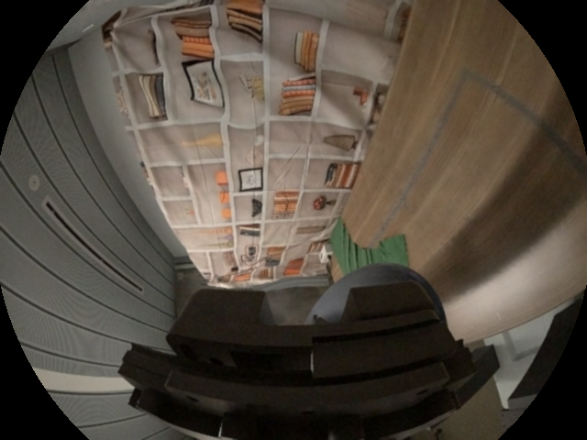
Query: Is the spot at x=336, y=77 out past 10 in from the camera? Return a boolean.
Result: true
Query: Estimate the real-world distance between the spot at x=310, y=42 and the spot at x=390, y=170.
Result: It comes to 47.6 cm.
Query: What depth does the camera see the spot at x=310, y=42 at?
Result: The camera is 43.1 cm from the spot at x=310, y=42.
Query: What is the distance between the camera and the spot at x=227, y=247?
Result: It's 107.0 cm away.
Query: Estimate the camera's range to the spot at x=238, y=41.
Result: Approximately 39.1 cm.
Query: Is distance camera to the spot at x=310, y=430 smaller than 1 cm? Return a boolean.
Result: false
